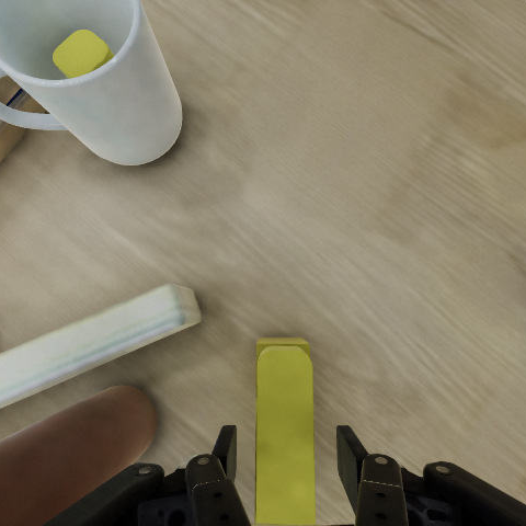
Say how far the tool tip is from the spot at (x=392, y=304). Use centimeters. Number only.
=> 12.1
Say how far the tool tip is from the spot at (x=515, y=149). Use centimeters. Number only.
=> 26.7
